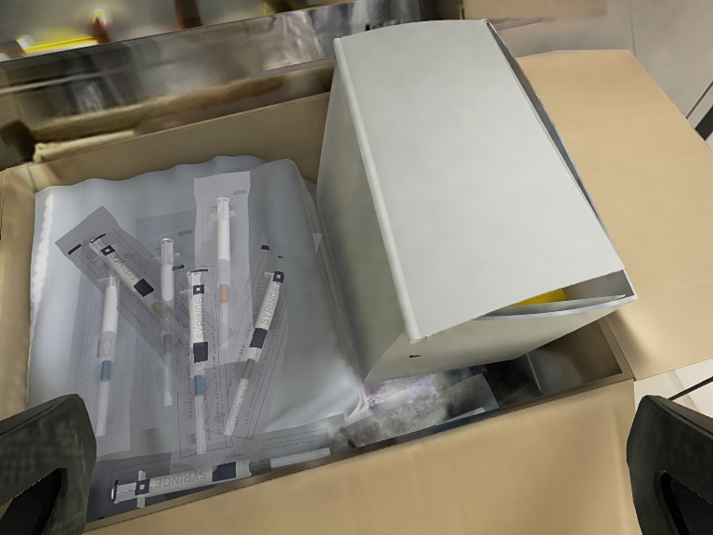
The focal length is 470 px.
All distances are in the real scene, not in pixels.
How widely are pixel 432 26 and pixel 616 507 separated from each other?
1.056ft

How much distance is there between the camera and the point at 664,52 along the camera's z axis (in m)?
0.47

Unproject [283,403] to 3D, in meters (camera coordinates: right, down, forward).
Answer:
(-0.047, 0.088, 0.306)

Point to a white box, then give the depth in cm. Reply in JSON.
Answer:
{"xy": [453, 188], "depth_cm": 24.9}

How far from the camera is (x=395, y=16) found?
0.37 meters

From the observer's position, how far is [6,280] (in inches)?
13.38

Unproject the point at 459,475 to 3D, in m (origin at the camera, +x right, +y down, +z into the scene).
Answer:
(0.058, 0.116, 0.265)

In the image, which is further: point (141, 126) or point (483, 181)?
point (141, 126)

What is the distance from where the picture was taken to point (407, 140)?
0.886ft

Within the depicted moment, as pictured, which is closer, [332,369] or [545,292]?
[545,292]

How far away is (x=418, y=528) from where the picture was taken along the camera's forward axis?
0.877 ft

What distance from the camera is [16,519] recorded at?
71 mm

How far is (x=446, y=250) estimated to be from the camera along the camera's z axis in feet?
0.76

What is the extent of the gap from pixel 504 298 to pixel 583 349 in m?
0.13

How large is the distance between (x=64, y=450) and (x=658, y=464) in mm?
93

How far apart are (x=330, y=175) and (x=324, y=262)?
0.242 feet

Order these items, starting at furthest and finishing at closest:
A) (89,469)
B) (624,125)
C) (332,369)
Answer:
1. (624,125)
2. (332,369)
3. (89,469)

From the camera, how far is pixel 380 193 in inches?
9.98
